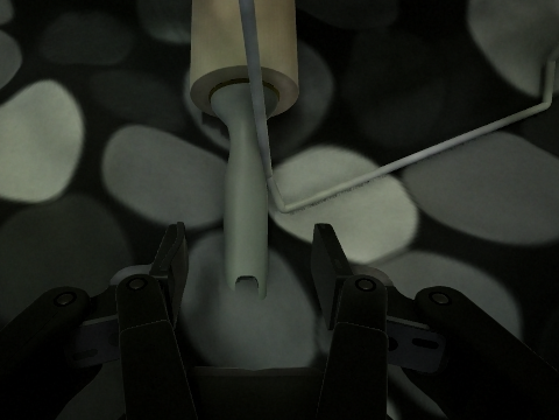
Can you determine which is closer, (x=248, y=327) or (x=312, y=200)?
(x=248, y=327)

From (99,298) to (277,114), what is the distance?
0.173 m

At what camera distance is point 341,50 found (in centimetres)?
25.9

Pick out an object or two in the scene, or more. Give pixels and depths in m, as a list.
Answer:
- white wire rack [253, 54]: 0.149 m

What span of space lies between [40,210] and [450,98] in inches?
10.96

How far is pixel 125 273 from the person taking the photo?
11.6 cm

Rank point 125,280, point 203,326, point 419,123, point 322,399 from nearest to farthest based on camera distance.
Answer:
point 322,399 → point 125,280 → point 203,326 → point 419,123

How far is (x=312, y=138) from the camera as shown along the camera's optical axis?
24.7 centimetres

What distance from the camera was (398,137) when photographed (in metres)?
0.271

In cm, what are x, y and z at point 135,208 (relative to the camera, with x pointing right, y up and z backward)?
(-7.3, 0.1, -18.6)

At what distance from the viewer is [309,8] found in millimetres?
272

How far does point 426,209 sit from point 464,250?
3.3cm

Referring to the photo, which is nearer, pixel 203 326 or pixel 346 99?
pixel 203 326

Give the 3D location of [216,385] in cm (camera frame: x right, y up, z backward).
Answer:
(-1.3, -3.7, -7.8)

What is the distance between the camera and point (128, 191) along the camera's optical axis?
0.188 m

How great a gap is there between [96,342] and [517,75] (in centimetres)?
31.2

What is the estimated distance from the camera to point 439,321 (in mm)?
99

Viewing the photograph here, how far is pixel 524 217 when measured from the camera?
22.8cm
